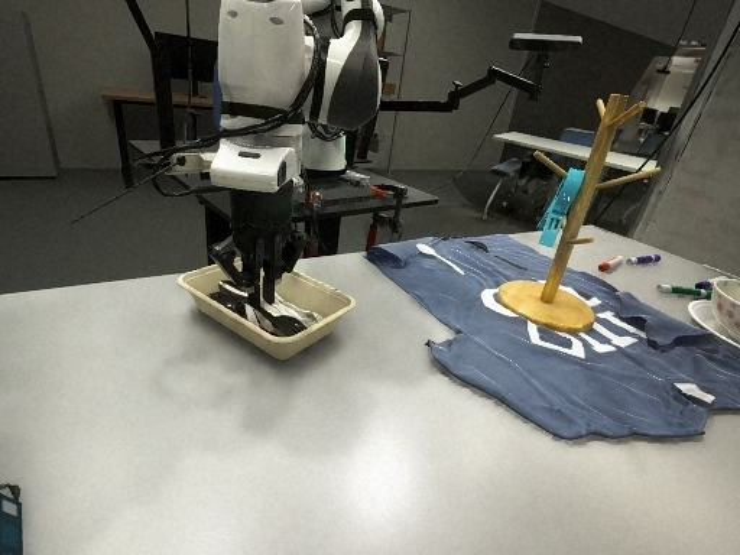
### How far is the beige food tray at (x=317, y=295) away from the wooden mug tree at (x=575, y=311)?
0.444 m

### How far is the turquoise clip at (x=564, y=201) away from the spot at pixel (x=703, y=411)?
0.331 m

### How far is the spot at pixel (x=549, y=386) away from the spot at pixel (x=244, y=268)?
0.423 m

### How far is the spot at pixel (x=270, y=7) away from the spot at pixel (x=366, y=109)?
0.153 m

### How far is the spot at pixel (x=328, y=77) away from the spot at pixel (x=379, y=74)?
0.065 m

